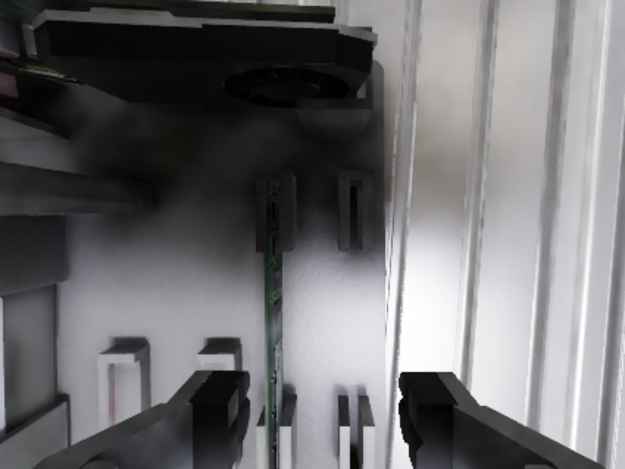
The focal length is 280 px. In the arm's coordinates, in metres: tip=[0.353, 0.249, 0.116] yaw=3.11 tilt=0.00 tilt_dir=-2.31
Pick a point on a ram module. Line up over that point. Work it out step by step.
Ram module: pixel (272, 409)
Spot straight below the gripper: (326, 321)
Offset right in the image: about -0.023 m
Offset up in the image: about -0.030 m
Image right, in the arm's axes = (cos(yaw), sin(yaw)) = (cos(3.11), sin(3.11)) = (-1.000, 0.032)
Image up, in the arm's axes = (-sin(yaw), cos(yaw)) = (-0.032, -1.000)
Move = offset right * image right + offset up * image up = -0.023 * (-1.000, 0.032) + (-0.030) * (-0.032, -1.000) = (0.024, 0.029) m
New position = tip + move = (0.353, 0.249) + (0.024, 0.029) = (0.377, 0.278) m
Distance to move = sqrt(0.024^2 + 0.029^2) = 0.038 m
Already lined up (within 0.02 m)? 0.038 >= 0.02, so no
